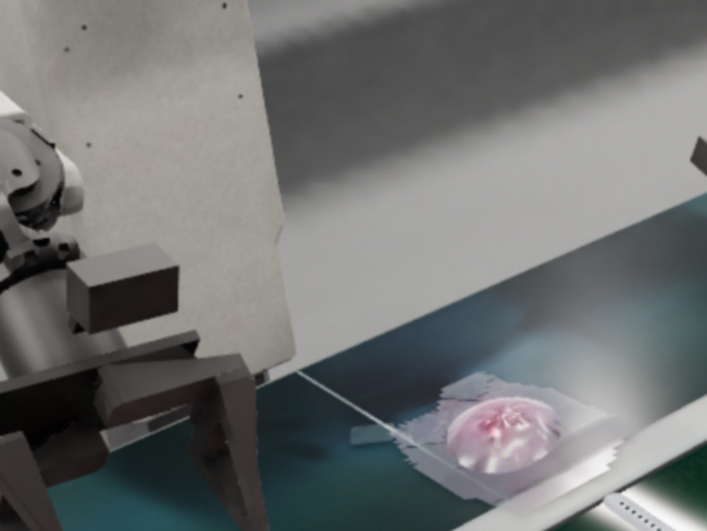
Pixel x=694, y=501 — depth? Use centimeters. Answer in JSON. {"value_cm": 101}
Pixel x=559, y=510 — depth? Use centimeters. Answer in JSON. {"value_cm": 101}
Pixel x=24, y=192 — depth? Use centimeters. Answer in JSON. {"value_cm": 78}
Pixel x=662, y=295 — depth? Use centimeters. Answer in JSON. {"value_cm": 128}
